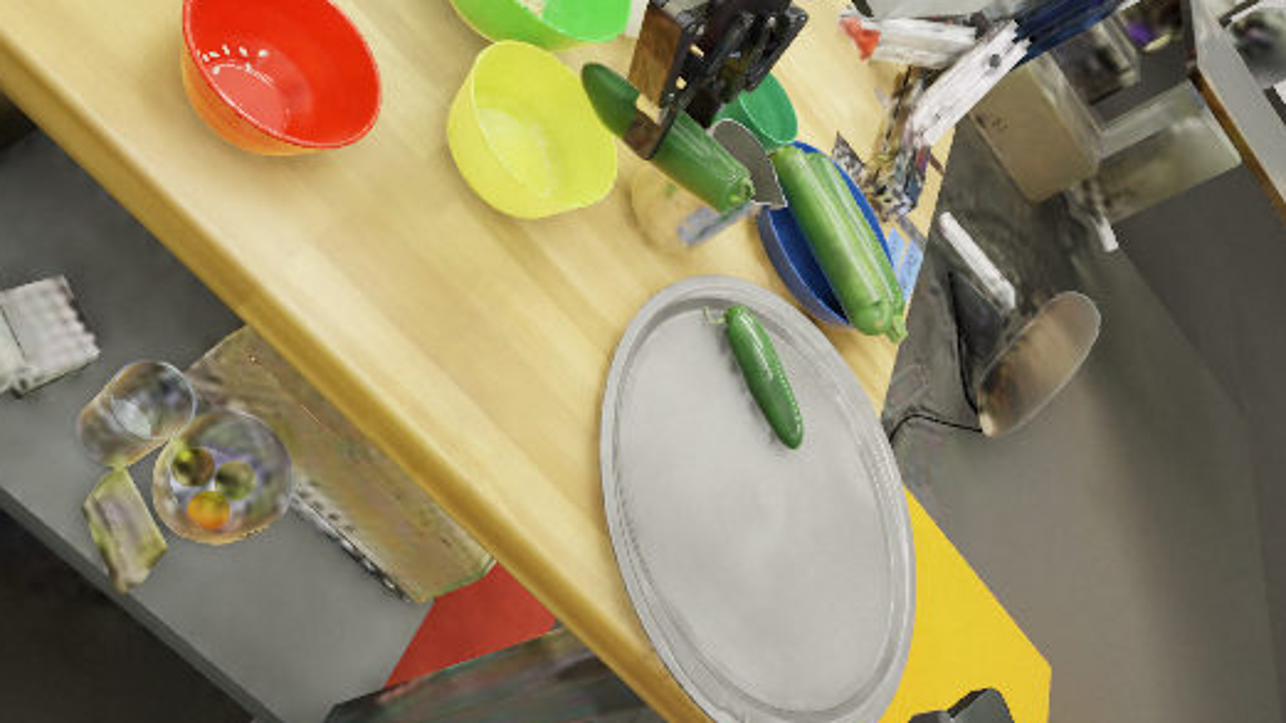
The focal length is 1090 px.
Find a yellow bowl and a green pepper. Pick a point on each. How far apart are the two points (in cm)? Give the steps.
Yellow bowl: pixel (519, 124), depth ≈ 75.1 cm
Green pepper: pixel (707, 176), depth ≈ 63.2 cm
Difference in the image plane ≈ 13.4 cm
Depth difference = 75.1 - 63.2 = 11.9 cm
Straight-line distance = sqrt(difference in the image plane^2 + depth difference^2) = sqrt(13.4^2 + 11.9^2) = 17.9 cm
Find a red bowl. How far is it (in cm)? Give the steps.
Location: (294, 99)
Edges: (182, 57), (374, 57)
Size in pixels = 374 - 182 = 192 px
Real size ≈ 10.5 cm
Depth = focal length * real size / size in pixels = 1090 * 10.5 / 192 = 59.6 cm
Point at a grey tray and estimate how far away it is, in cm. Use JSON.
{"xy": [719, 595], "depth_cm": 70.0}
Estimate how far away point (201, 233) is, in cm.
54.8
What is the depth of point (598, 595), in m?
0.633
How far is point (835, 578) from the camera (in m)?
0.796
